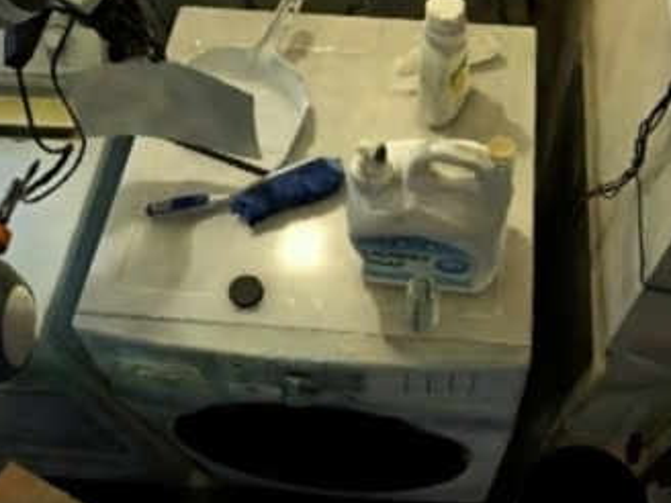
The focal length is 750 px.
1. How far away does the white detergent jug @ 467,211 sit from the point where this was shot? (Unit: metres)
0.98m
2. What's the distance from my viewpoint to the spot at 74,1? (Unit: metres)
0.91m
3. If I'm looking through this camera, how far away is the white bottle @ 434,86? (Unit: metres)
1.21m
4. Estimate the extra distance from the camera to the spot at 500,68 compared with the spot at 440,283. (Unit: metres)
0.24m
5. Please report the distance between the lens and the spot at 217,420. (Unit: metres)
1.29m
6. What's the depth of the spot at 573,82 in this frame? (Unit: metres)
1.51m
